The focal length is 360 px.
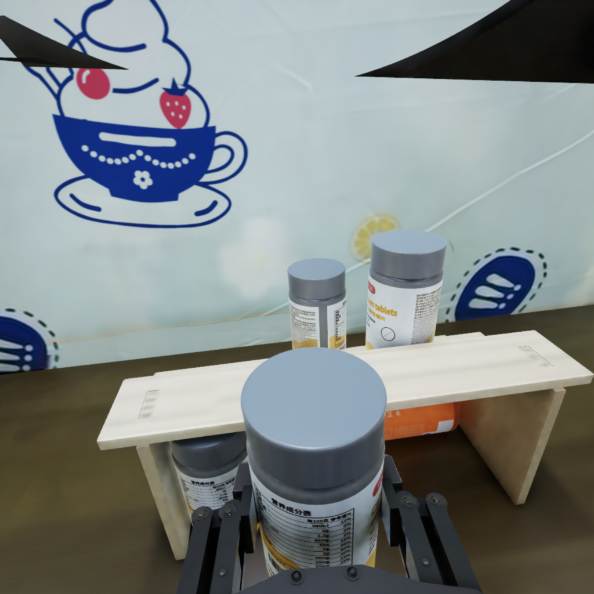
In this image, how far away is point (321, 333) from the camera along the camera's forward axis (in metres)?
0.323

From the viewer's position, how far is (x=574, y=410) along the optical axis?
36.1 centimetres

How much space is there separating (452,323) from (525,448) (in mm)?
267

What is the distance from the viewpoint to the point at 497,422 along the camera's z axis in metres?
0.290

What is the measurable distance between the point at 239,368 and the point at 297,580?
0.503 ft

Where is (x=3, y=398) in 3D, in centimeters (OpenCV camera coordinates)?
(-33.4, 11.5, 41.6)

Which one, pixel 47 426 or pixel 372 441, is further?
pixel 47 426

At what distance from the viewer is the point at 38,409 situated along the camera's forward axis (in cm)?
39.6

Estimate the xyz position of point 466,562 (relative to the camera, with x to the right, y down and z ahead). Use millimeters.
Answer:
(52, 82, 112)

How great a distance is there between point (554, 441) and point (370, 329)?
0.687 feet

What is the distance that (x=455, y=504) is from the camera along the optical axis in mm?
283

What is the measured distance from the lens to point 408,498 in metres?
0.136

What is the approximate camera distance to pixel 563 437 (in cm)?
33.4

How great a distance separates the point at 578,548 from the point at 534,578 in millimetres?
43

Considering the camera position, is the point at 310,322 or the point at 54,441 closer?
the point at 310,322

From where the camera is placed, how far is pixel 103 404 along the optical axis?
400 mm

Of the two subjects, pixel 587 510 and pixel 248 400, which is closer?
pixel 248 400

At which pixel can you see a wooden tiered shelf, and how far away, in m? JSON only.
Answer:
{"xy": [491, 398], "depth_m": 0.294}
